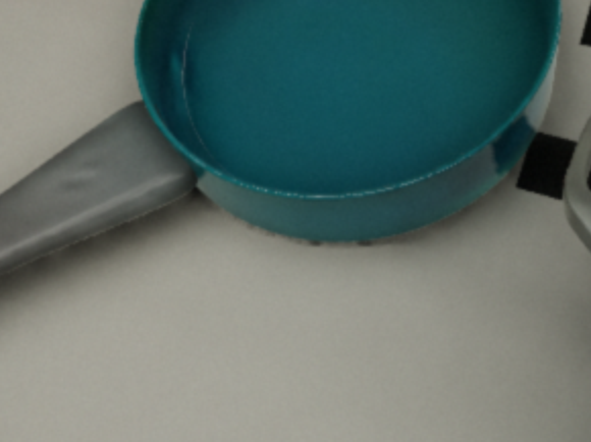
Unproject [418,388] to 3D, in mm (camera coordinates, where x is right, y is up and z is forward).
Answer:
(29, -39, 260)

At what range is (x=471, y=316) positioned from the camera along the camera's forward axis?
267 millimetres

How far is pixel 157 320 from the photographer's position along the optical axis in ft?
0.921

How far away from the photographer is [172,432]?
10.42 inches

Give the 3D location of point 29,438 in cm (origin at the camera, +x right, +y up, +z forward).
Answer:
(-6.7, -5.5, 27.0)

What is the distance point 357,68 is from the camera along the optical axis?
0.306 m

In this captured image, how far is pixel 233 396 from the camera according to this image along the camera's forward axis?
26.7 centimetres

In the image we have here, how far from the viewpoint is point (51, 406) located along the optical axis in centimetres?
27.3

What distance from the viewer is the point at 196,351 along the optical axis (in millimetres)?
275

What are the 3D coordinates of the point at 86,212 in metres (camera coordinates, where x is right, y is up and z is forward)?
(-0.054, 0.002, 0.275)

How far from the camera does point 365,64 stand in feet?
1.004

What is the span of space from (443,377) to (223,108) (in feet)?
0.326

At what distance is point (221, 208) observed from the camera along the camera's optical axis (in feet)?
0.966
